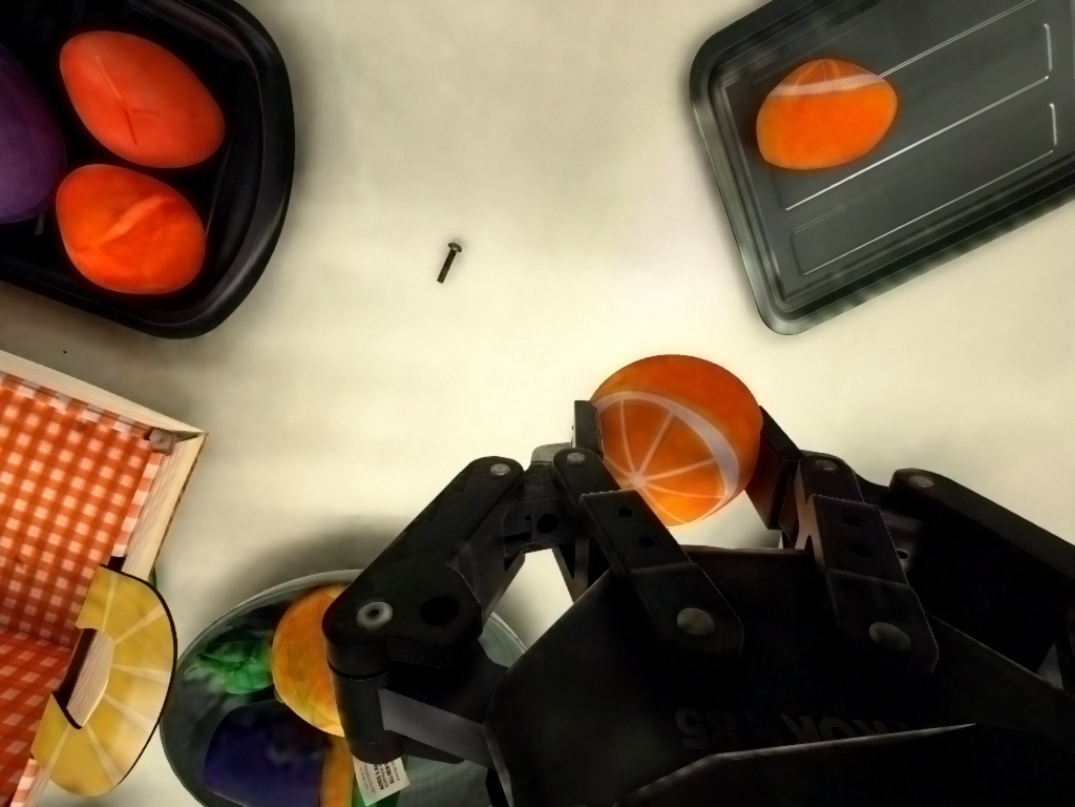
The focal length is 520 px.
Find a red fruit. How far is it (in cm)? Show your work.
Position in the image: (156, 130)
Opposite edges: (91, 134), (186, 62)
Size in pixels = √((186 - 91)² + (134 - 62)²) = 119 px
True size ≈ 5.0 cm
Depth = focal length · true size / size in pixels = 520 · 5.0 / 119 = 21.8 cm
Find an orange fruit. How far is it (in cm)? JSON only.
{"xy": [794, 120], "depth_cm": 23.3}
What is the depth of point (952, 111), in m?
0.289
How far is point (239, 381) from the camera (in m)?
0.297
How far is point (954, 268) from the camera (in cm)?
32.5
